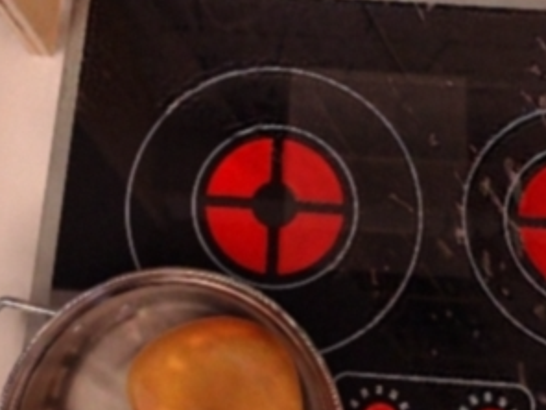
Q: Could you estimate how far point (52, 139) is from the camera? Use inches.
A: ~7.9 inches
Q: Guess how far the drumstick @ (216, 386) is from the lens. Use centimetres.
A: ~15.1 centimetres
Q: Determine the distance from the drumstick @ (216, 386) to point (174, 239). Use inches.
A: ~2.4 inches
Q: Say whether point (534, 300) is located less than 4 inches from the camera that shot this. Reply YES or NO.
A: NO
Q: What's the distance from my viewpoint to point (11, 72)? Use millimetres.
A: ~207 millimetres
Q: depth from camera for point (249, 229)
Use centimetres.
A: ~19.7 centimetres
